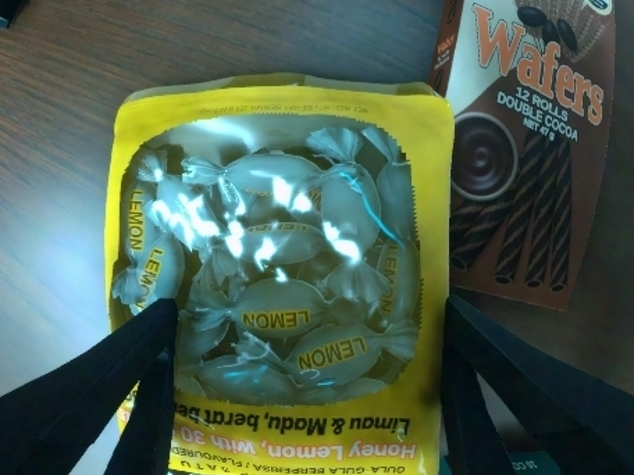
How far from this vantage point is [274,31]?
0.117 meters

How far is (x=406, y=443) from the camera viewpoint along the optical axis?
0.282ft

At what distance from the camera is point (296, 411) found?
8.6 centimetres

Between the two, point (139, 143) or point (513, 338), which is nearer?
point (513, 338)

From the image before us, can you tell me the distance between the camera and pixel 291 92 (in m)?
0.101

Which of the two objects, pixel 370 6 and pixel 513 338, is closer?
pixel 513 338

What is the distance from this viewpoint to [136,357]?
6.5 cm

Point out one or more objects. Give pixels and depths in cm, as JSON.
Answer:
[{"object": "yellow candy bag", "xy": [295, 175], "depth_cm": 9.0}]

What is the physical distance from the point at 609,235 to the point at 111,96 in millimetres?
230

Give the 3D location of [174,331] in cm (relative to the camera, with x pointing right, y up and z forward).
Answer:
(-3.8, -2.5, 8.9)

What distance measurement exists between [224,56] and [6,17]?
4.54 inches

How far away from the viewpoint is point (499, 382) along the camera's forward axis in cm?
6.1

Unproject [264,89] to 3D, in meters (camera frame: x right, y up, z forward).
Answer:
(-0.016, 0.044, 0.102)

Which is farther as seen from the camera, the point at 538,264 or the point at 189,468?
the point at 538,264

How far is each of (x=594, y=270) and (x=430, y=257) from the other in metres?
0.117

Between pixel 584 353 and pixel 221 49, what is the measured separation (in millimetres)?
220

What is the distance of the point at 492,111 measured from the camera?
102 mm

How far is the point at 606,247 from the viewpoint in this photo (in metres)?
0.139
